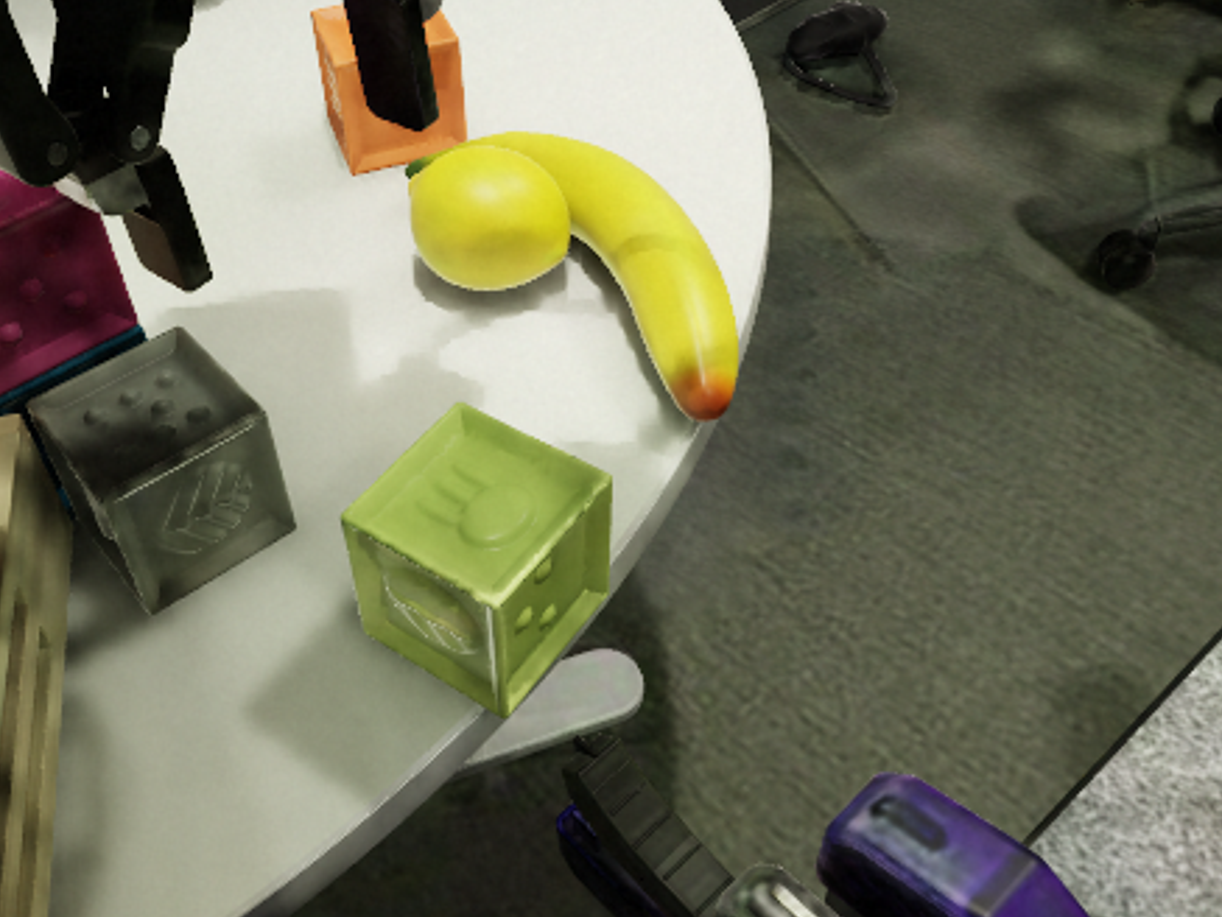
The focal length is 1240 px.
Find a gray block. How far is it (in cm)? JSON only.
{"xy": [144, 482], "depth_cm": 34.9}
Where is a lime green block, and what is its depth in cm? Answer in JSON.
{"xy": [440, 577], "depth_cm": 31.6}
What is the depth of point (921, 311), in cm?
156.2
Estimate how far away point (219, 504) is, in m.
0.38
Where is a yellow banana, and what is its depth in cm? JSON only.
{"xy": [624, 197], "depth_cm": 45.5}
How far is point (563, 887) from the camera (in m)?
1.07
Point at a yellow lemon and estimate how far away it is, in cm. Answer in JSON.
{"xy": [493, 239], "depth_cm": 44.5}
